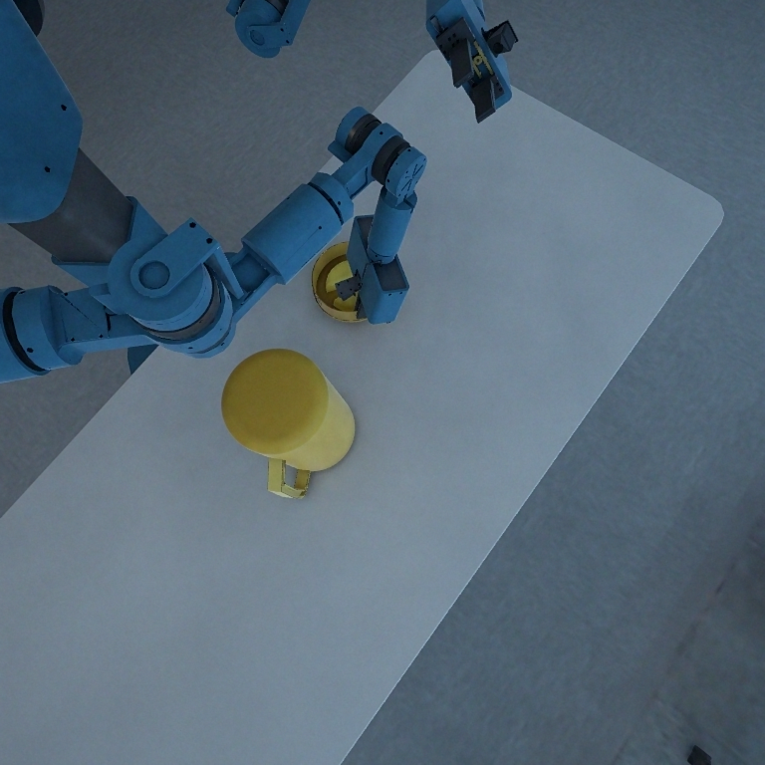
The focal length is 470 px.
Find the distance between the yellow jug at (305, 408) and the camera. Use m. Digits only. 0.576
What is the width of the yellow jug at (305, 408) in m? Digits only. 0.142
